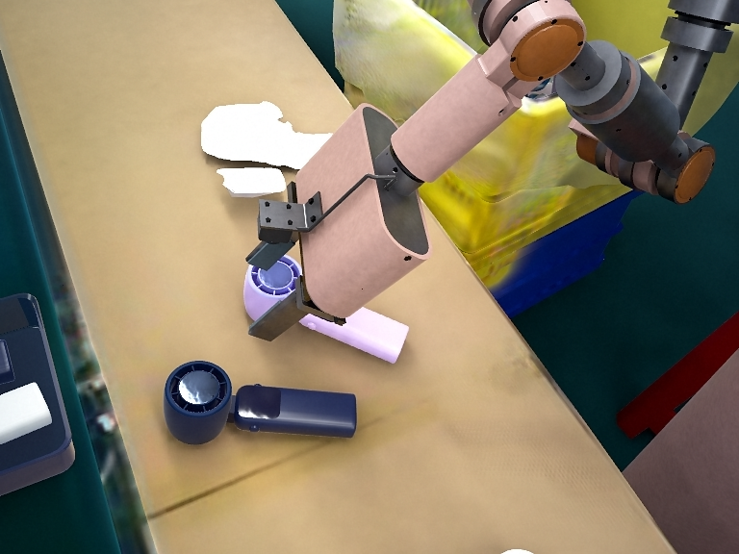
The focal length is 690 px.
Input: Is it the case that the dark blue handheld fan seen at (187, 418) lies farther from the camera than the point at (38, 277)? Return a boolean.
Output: False
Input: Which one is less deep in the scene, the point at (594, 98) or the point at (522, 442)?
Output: The point at (594, 98)
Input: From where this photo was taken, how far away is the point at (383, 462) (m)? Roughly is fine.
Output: Around 0.60 m
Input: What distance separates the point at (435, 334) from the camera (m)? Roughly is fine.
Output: Around 0.69 m
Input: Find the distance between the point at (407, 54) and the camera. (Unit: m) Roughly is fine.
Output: Around 1.08 m
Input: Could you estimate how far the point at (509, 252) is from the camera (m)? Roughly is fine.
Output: Around 1.30 m
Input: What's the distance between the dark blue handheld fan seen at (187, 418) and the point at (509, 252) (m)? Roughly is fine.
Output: Around 0.87 m
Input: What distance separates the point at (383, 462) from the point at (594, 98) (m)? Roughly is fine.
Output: Around 0.34 m
